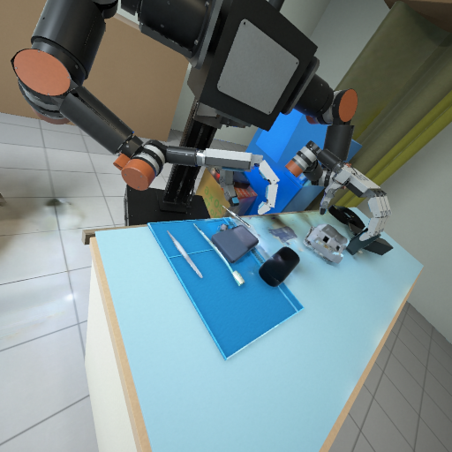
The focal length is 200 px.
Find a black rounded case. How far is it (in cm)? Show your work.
Pixel: (270, 272)
Edges: (270, 256), (288, 275)
Size in the image = sqrt((288 - 270)**2 + (275 - 256)**2) = 26 px
Real size ~ 5.9 cm
Depth = focal length * real size / size in the image = 200 * 5.9 / 26 = 45.4 cm
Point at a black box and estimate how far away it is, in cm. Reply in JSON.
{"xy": [375, 248], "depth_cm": 89.2}
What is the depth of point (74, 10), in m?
0.44
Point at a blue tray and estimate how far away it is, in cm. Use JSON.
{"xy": [210, 296], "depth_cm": 39.1}
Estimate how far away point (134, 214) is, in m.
1.11
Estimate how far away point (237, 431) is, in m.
0.27
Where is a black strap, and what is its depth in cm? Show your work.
Pixel: (351, 220)
Edges: (330, 206), (364, 227)
Size in the image = sqrt((364 - 330)**2 + (227 - 206)**2) = 40 px
Real size ~ 20.0 cm
Depth = focal length * real size / size in the image = 200 * 20.0 / 40 = 100.0 cm
